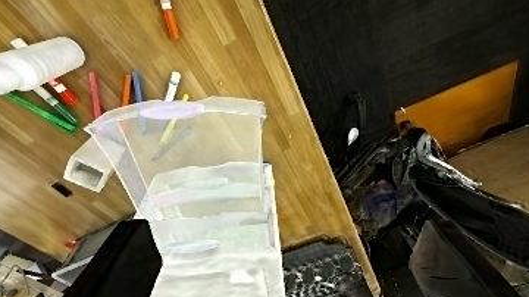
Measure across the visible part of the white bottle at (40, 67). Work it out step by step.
Real span ≈ 5.9 cm
Edge pixels: (33, 44), (45, 83)
Apparent span = √((45 − 33)² + (83 − 44)²) = 41 px
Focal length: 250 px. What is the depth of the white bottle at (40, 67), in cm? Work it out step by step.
Distance from the camera = focal length × real span / apparent span = 250 × 5.9 / 41 = 36.0 cm
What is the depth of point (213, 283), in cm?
41.6
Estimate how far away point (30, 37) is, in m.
0.43
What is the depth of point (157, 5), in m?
0.42
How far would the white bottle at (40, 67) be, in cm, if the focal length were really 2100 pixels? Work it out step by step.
Distance from the camera = focal length × real span / apparent span = 2100 × 5.9 / 41 = 302.2 cm
